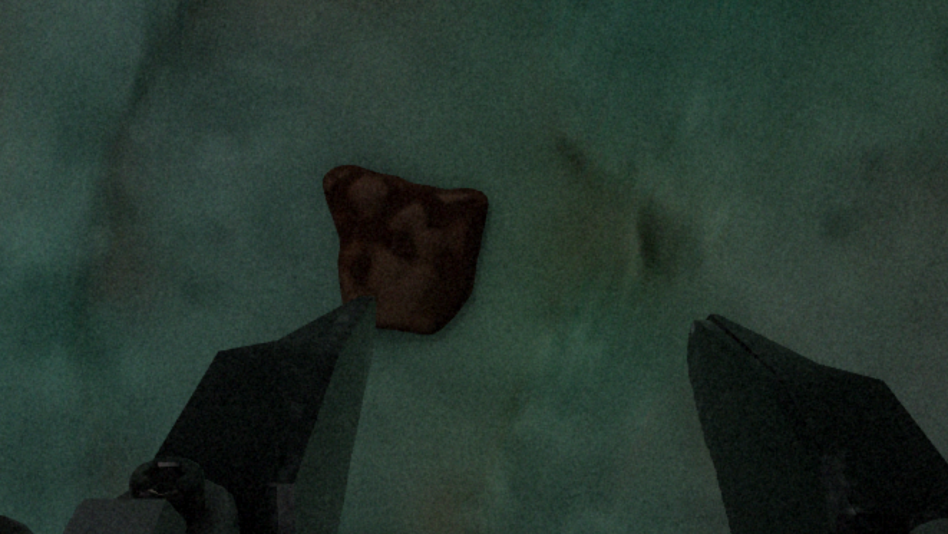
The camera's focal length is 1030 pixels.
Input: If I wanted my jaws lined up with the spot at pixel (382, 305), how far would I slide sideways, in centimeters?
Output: left 2.4 centimeters
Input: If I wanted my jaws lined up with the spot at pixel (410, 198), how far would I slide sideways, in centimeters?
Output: left 1.9 centimeters
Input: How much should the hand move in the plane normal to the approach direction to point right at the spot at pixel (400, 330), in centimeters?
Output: left 2.1 centimeters and down 1.5 centimeters
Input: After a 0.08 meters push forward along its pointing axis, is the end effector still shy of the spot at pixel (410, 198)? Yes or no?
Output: no
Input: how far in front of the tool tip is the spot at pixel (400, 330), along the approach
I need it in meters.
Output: 0.035 meters
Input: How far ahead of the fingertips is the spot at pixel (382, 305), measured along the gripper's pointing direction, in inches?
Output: 1.3 inches
